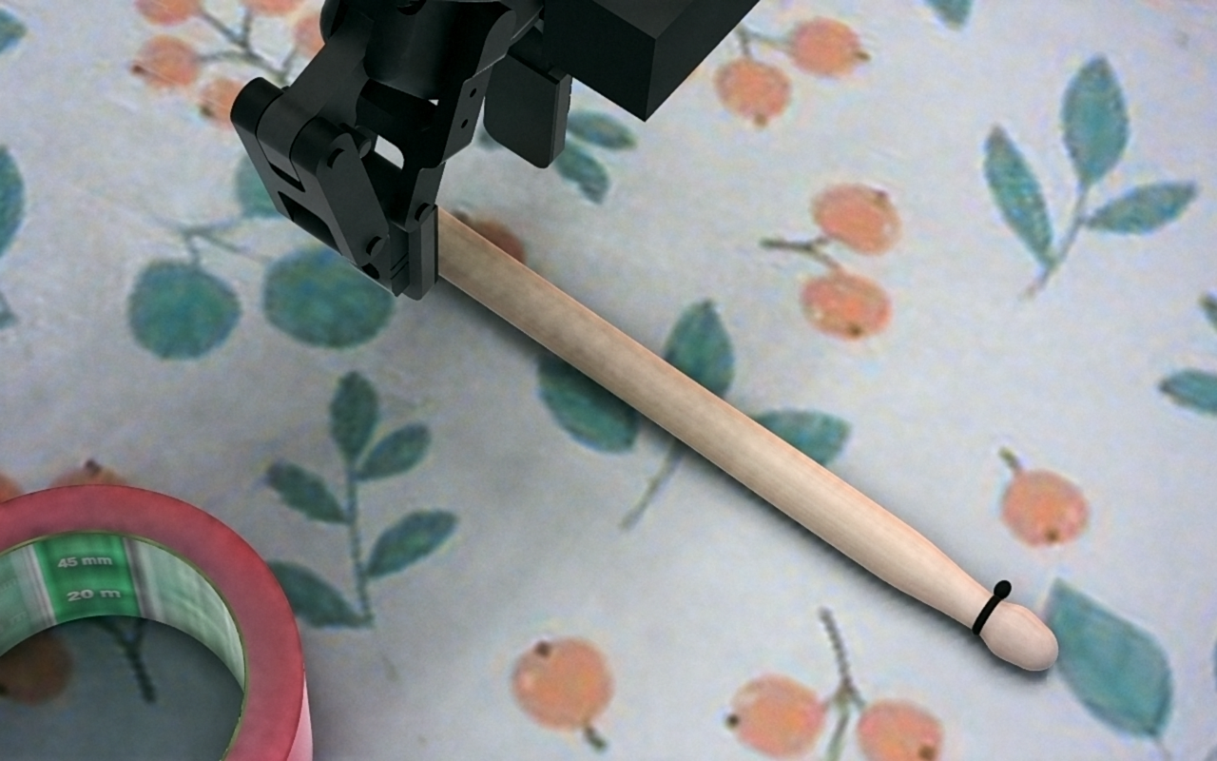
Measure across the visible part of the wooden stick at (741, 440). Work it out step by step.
Actual size ~ 1.5 cm
Endpoints: (723, 469), (754, 421)
Size in pixels = sqrt((754 - 723)**2 + (469 - 421)**2) = 57 px
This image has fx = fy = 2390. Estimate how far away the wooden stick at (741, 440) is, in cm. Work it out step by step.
Distance = focal length * actual size / size in pixels = 2390 * 1.5 / 57 = 62.9 cm
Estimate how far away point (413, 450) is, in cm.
62.5
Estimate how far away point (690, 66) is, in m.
0.463
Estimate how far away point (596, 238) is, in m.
0.664
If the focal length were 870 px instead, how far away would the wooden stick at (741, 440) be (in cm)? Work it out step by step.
Distance = focal length * actual size / size in pixels = 870 * 1.5 / 57 = 22.9 cm
